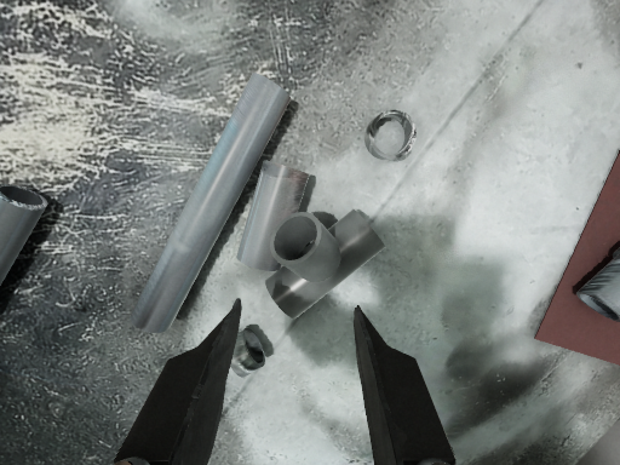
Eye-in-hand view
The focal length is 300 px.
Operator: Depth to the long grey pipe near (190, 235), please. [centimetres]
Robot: approximately 14.9 centimeters
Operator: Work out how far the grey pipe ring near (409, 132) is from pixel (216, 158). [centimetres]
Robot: approximately 10.1 centimeters
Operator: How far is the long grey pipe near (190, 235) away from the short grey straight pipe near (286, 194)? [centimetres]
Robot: approximately 5.3 centimeters
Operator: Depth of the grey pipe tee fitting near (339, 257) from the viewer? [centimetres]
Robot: approximately 14.8 centimeters
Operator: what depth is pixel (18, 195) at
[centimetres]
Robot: approximately 15.9 centimeters
